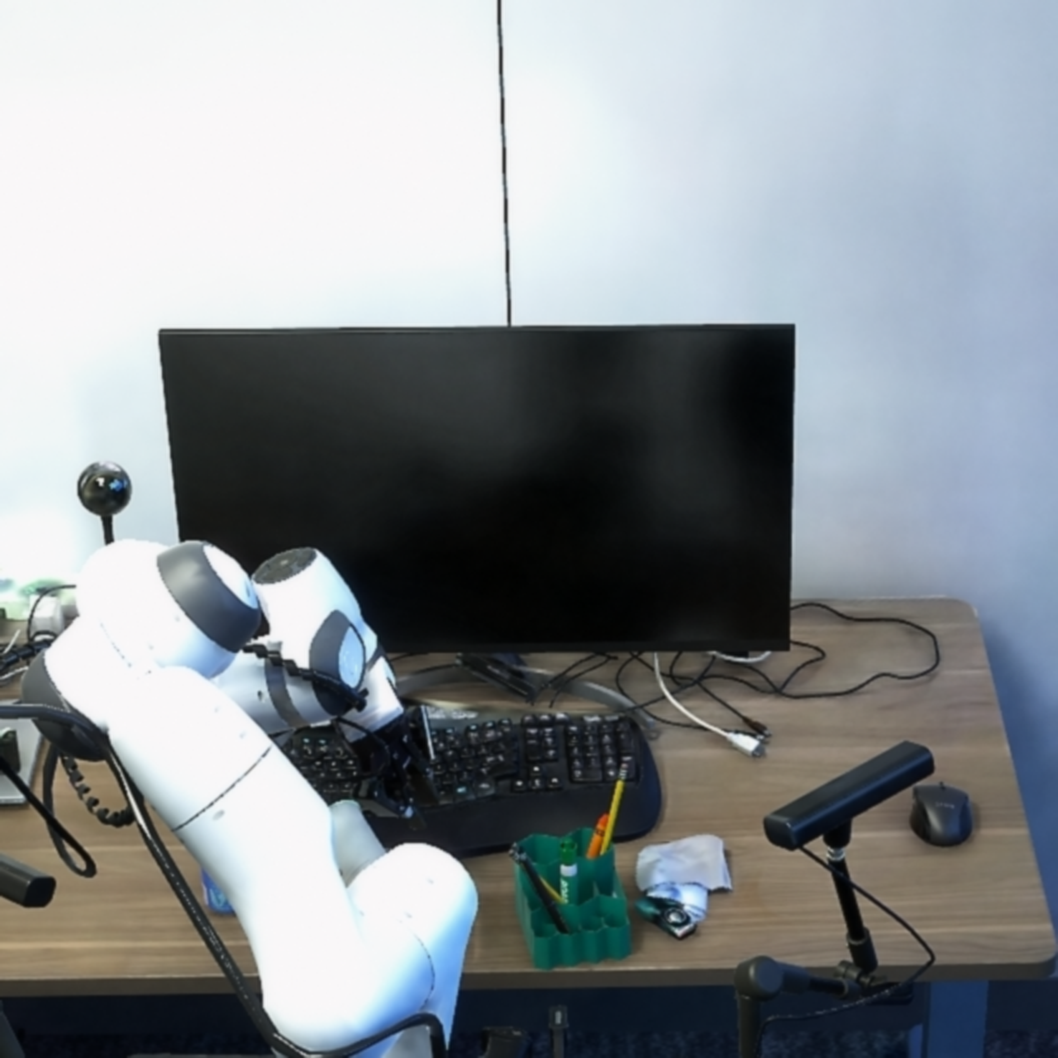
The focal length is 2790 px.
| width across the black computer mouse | 0.2 feet. |
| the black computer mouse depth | 10.1 feet. |
